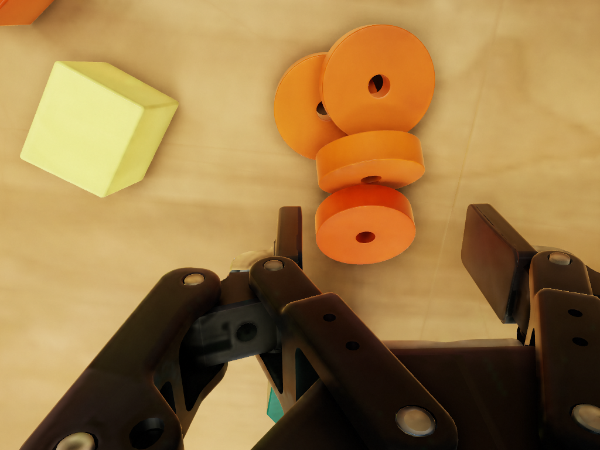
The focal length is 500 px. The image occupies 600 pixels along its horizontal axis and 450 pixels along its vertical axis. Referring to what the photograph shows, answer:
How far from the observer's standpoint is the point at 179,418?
4.00 inches

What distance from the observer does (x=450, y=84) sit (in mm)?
179

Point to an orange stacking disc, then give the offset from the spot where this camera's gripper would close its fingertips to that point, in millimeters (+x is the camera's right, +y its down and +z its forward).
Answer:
(342, 218), offset (-13, -3, 4)

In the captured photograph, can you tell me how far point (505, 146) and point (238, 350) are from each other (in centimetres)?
13.1

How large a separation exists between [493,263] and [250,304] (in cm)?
7.3

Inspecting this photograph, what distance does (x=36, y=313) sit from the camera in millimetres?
211

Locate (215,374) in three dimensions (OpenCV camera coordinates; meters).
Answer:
(-0.020, 0.035, 0.118)

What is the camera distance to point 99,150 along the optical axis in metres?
0.155

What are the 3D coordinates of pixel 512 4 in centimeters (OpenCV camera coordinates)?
(7.2, -7.5, 16.9)

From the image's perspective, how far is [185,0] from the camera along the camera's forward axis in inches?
6.49

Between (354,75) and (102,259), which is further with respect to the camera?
(102,259)

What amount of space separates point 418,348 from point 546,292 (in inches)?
1.15

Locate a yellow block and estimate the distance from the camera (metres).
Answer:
(81, 137), 0.153 metres

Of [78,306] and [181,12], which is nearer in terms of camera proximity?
[181,12]

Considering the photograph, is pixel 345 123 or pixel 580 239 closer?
pixel 345 123

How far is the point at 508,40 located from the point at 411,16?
0.118 feet

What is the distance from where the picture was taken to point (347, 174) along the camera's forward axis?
0.535ft

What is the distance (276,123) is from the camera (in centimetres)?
17.2

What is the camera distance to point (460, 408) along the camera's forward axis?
81 millimetres
